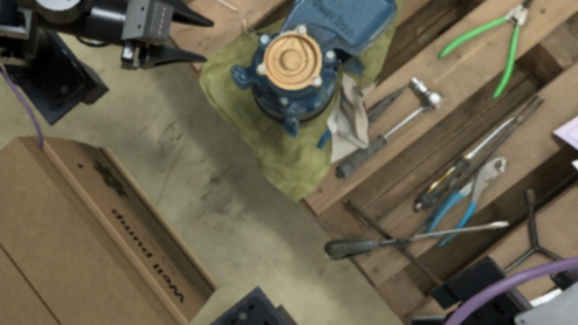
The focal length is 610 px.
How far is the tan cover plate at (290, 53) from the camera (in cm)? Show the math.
Physical size ≈ 7.4 cm
Opposite edges: (282, 88), (309, 37)
Apparent size = √((309 − 282)² + (88 − 37)²) = 58 px
Distance from the camera = focal length × physical size ÷ apparent size = 610 × 7.4 ÷ 58 = 77.8 cm
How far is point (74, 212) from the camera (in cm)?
89.0
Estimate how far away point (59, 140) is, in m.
1.03
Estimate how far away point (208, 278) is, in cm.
122.7
